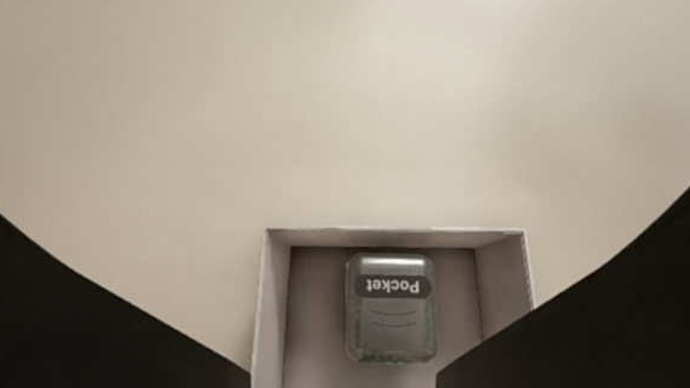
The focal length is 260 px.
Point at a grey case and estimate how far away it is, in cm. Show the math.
Pixel: (373, 314)
Endpoints: (391, 254), (391, 364)
Span in pixels = 364 - 254 = 110 px
Physical span ≈ 4.6 cm
Depth = focal length × physical span / span in pixels = 260 × 4.6 / 110 = 10.9 cm
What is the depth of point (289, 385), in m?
0.141
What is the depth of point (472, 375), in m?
0.056
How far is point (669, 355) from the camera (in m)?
0.023
